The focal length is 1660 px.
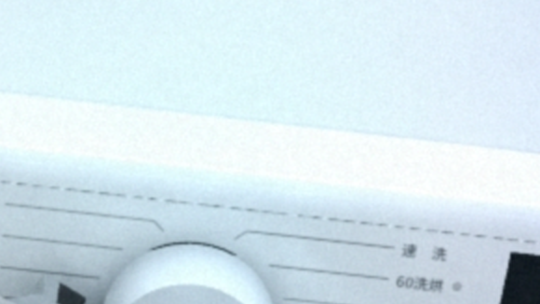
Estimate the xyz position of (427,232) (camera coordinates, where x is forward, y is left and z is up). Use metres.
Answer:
(0.518, -0.048, -0.025)

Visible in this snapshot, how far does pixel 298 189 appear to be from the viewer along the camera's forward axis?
1.683 ft

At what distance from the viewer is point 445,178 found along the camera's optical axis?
522mm

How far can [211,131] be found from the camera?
0.523 m

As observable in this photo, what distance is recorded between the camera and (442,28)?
1.939 ft

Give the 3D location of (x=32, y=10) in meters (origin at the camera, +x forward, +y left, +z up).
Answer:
(0.564, 0.081, 0.048)

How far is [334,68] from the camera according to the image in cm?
56.1

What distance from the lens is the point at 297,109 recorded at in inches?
21.23

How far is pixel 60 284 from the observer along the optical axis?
1.626 feet

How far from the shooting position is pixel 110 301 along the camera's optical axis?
51.3 centimetres

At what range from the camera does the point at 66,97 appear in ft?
1.727

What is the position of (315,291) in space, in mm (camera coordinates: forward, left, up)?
(523, -14, -44)

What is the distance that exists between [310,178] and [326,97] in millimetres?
42
